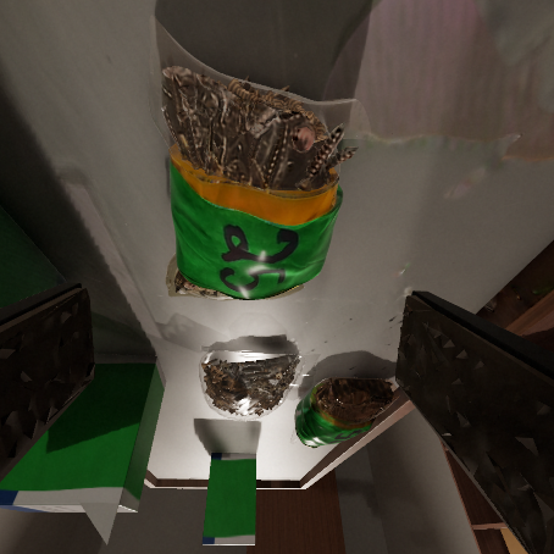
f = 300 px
### Let me know how far beyond point [3, 106] point [65, 469] sits along the viewing direction. (Unit: millimetres) Format: JSON
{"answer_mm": 107}

### Let me know how far beyond point [106, 381] the green carton at pixel [238, 507] sits along the viewing direction. (Unit: millimetres) Format: JSON
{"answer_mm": 294}

### Let me know how far beyond point [232, 239] point [37, 199] sits along the viewing direction. (Unit: millimetres) Format: JSON
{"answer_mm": 39}

### Let me know how far beyond point [101, 147] point [269, 332] sits along the viewing direction. (Unit: millimetres) Format: JSON
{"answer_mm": 130}

### how far away is point [101, 147] from the green carton at pixel [238, 507]
(Unit: millimetres) Format: JSON
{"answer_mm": 639}

### Calculate the distance from point [65, 469] to point [3, 106]. (Unit: millimetres) Format: JSON
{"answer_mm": 242}

